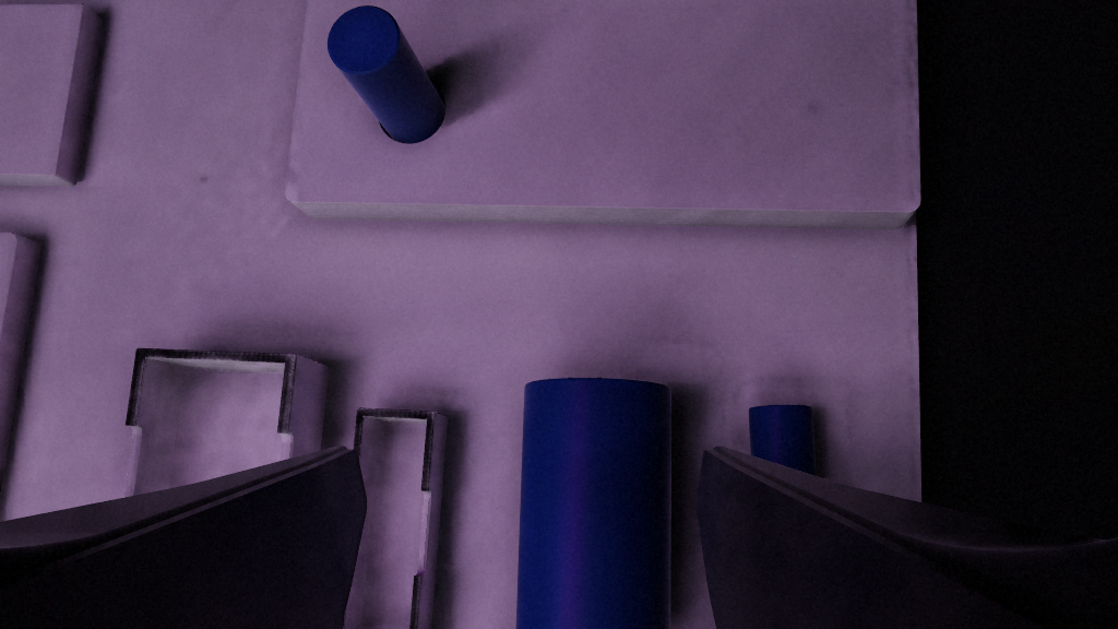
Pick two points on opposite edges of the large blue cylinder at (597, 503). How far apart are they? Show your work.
True span ≈ 3.1 cm
Edge pixels: (520, 502), (671, 504)
Apparent span = √((671 - 520)² + (504 - 502)²) = 151 px
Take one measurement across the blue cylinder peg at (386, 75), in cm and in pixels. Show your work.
True span ≈ 1.5 cm
Edge pixels: (357, 93), (416, 57)
Apparent span = √((416 - 357)² + (93 - 57)²) = 69 px
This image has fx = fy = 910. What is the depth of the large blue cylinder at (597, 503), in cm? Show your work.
Distance from the camera = focal length · true span / apparent span = 910 · 3.1 / 151 = 18.7 cm
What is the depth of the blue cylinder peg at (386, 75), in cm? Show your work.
Distance from the camera = focal length · true span / apparent span = 910 · 1.5 / 69 = 19.8 cm
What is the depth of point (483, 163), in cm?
21.9
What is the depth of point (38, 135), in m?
0.241
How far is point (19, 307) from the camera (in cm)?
23.7
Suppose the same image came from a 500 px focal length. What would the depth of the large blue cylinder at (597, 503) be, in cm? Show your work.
Distance from the camera = focal length · true span / apparent span = 500 · 3.1 / 151 = 10.3 cm
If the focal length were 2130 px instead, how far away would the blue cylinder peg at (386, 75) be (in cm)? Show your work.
Distance from the camera = focal length · true span / apparent span = 2130 · 1.5 / 69 = 46.3 cm
